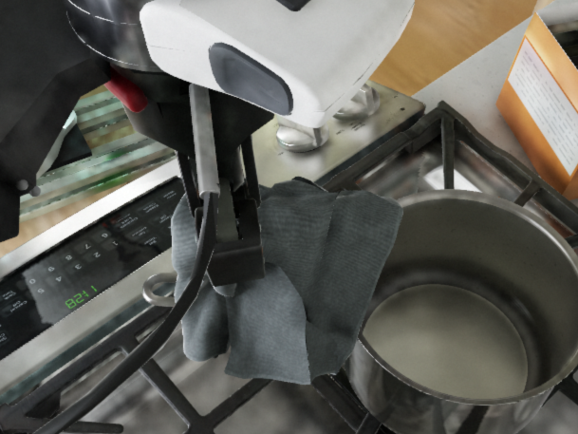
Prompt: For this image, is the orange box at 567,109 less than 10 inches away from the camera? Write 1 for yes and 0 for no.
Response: 0

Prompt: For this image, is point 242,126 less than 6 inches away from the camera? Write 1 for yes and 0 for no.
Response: 0

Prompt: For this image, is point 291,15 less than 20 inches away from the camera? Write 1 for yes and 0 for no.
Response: 1

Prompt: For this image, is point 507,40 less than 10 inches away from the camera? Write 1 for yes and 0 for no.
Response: 0

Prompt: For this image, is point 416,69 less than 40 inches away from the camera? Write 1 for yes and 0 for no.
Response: 0

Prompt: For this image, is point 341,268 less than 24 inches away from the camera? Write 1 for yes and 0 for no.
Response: 1

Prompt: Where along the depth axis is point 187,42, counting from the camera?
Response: 10.5 inches.

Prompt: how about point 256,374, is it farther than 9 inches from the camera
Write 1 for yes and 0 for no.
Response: 1

